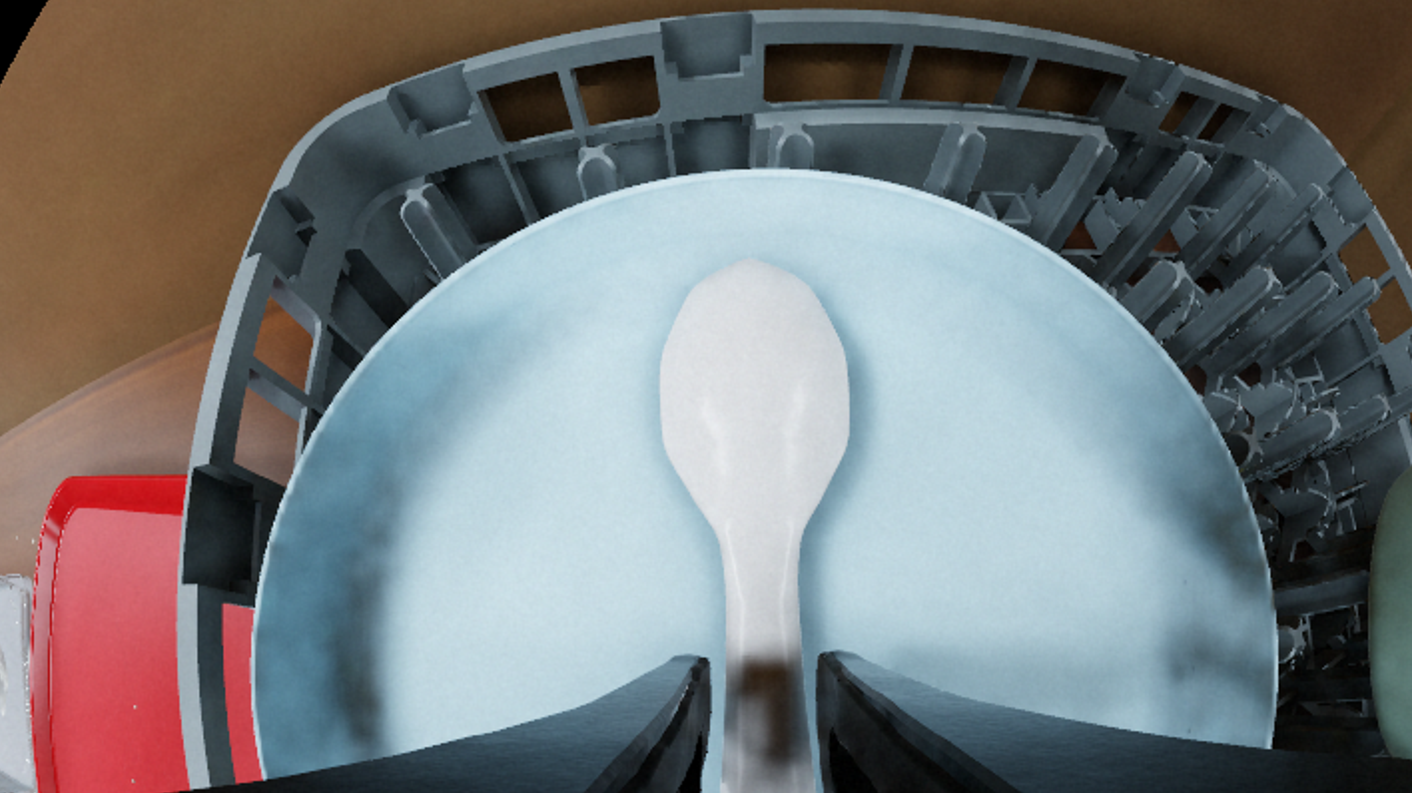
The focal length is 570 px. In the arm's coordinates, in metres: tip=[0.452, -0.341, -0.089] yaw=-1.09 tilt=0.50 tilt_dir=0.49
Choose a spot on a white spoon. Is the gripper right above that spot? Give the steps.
White spoon: pixel (718, 389)
Spot straight below the gripper: (761, 692)
Gap right in the image ≈ -0.006 m
Gap up in the image ≈ 0.048 m
Image right, in the arm's axes = (cos(yaw), sin(yaw)) = (cos(-1.09), sin(-1.09)) = (0.462, -0.887)
Image up, in the arm's axes = (-sin(yaw), cos(yaw)) = (0.887, 0.462)
Move = gap right × image right + gap up × image up = -0.006 × (0.462, -0.887) + 0.048 × (0.887, 0.462) = (0.040, 0.027) m
New position = tip + move = (0.452, -0.341) + (0.040, 0.027) = (0.492, -0.314) m
Distance to move = √(0.040² + 0.027²) = 0.048 m
Lined up (within 0.02 m)? 0.048 ≥ 0.02, so no
